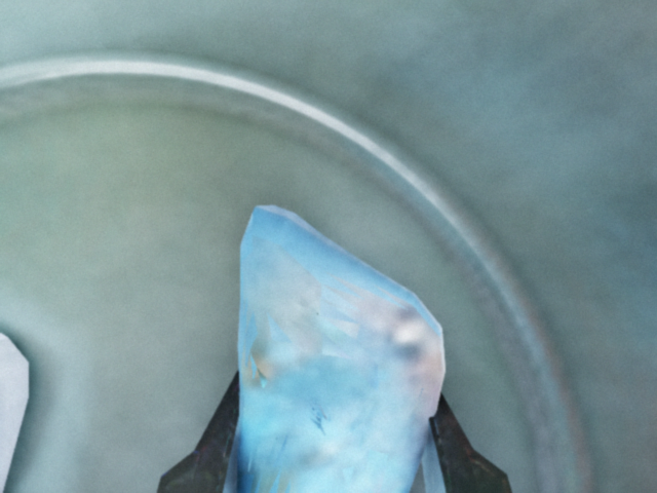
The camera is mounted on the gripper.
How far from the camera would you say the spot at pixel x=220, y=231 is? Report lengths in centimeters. 15.7cm
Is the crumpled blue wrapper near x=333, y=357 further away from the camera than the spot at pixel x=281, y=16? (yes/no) no
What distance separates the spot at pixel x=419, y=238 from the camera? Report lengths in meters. 0.156m
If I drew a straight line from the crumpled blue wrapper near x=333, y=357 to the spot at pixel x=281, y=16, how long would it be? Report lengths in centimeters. 9.2cm
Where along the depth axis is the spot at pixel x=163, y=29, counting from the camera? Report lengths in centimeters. 14.1cm
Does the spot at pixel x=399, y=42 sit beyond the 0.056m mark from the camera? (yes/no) yes
